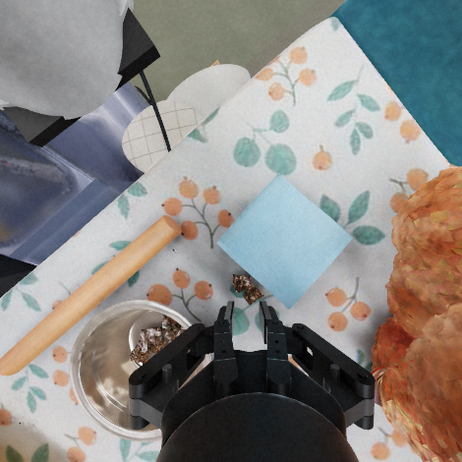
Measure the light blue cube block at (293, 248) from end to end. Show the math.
True span ≈ 7.5 cm
Edges: (247, 207), (321, 274)
Span in the image = sqrt((321 - 247)^2 + (274 - 207)^2) = 100 px
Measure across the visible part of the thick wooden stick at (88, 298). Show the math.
True span ≈ 2.6 cm
Edges: (78, 287), (95, 306)
Span in the image = sqrt((95 - 78)^2 + (306 - 287)^2) = 25 px
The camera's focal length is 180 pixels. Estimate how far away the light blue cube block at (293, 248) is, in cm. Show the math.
Depth = focal length * true span / span in the image = 180 * 7.5 / 100 = 13.5 cm
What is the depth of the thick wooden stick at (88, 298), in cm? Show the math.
Depth = focal length * true span / span in the image = 180 * 2.6 / 25 = 18.7 cm
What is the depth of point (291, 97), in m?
0.199
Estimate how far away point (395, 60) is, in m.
0.198
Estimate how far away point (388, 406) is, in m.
0.167
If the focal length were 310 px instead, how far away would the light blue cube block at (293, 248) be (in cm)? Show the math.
Depth = focal length * true span / span in the image = 310 * 7.5 / 100 = 23.2 cm
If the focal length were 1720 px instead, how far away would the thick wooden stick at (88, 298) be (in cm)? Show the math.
Depth = focal length * true span / span in the image = 1720 * 2.6 / 25 = 178.9 cm
